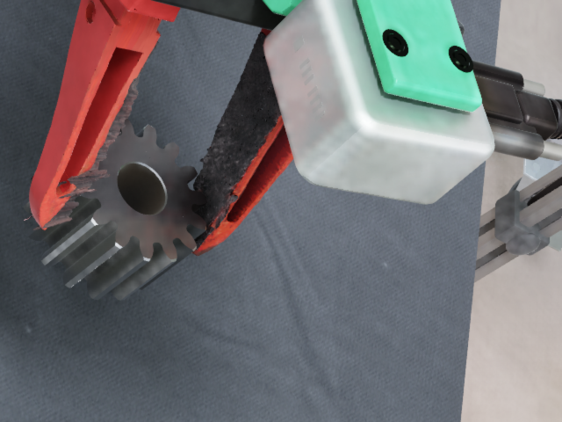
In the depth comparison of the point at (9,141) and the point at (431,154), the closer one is the point at (431,154).
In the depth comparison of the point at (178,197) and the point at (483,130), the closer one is the point at (483,130).
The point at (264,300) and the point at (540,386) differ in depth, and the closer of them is the point at (264,300).
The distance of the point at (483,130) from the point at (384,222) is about 0.259 m.
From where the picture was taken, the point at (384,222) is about 0.720 m away.
